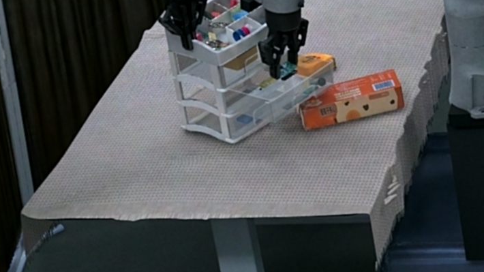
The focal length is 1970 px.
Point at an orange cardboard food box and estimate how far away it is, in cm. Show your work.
Position in the image: (367, 99)
Opposite edges: (298, 113), (401, 87)
Apparent span = √((401 − 298)² + (113 − 87)²) = 106 px
Actual span ≈ 22.2 cm
Depth = focal length × actual span / apparent span = 1970 × 22.2 / 106 = 412.6 cm
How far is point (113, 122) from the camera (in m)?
4.307
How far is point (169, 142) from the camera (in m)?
4.173
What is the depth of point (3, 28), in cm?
506.1
